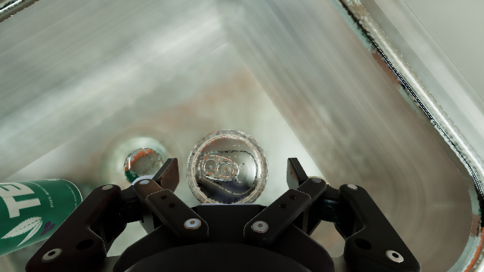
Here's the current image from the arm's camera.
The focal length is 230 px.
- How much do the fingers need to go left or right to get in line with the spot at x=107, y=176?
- Something like 6 inches left.
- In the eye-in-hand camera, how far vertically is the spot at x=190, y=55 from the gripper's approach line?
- 3 inches up relative to the gripper axis.
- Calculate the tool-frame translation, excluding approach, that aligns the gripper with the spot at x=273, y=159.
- Move the gripper 2 inches right and 1 inch down.
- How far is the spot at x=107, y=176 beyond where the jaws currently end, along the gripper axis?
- The spot at x=107, y=176: 2 inches.
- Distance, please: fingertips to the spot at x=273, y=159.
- The gap is 3 inches.
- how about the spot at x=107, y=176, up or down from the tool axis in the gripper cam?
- The gripper should go down.
